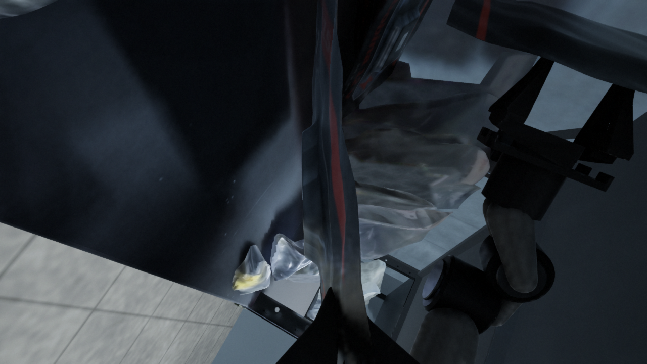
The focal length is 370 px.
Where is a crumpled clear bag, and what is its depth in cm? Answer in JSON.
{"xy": [283, 256], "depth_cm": 50.0}
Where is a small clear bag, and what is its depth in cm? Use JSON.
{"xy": [251, 271], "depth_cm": 41.3}
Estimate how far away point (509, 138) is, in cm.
41.4
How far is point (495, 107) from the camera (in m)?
0.35
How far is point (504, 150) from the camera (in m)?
0.31
